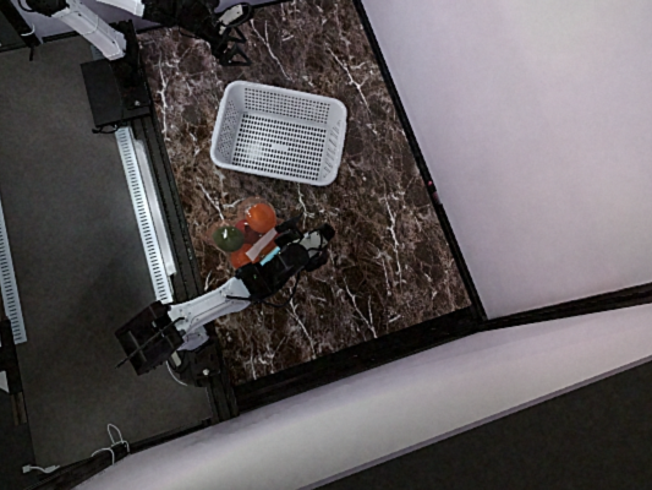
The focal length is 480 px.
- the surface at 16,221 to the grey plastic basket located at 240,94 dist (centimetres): 71
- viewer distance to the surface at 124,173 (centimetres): 136
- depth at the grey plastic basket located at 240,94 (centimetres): 139
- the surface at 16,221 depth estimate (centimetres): 130
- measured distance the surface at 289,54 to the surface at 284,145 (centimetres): 32
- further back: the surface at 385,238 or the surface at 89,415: surface at 385,238
